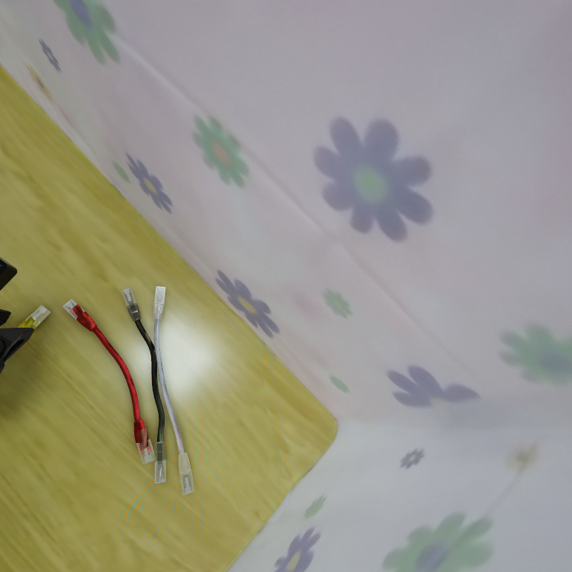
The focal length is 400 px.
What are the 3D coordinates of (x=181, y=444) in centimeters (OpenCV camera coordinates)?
(-11.8, 17.9, 45.1)

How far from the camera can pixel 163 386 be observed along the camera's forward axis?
18.28 inches

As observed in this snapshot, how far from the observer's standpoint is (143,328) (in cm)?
47.8

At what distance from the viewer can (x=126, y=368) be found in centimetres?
45.9

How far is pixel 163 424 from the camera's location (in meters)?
0.450

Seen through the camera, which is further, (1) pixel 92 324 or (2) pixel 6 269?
(1) pixel 92 324

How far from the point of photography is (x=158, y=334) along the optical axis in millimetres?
481

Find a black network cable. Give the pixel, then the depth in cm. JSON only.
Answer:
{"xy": [153, 373], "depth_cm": 46.5}

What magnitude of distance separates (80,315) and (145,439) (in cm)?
15.8

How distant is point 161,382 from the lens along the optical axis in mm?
465

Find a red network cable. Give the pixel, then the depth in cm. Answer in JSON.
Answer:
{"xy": [112, 351], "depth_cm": 45.9}

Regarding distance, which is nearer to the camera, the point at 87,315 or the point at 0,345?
the point at 0,345

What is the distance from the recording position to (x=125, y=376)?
456 millimetres

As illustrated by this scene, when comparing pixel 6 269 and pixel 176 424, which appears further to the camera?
pixel 176 424

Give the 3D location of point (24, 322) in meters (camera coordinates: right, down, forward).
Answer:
(-0.289, 0.040, 0.440)

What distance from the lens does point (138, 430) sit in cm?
44.1

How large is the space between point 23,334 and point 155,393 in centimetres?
14.9

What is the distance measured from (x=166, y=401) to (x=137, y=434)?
45 millimetres

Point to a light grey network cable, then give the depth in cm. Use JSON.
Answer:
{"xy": [170, 410], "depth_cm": 45.9}

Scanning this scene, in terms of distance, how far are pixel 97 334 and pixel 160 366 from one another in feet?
0.262
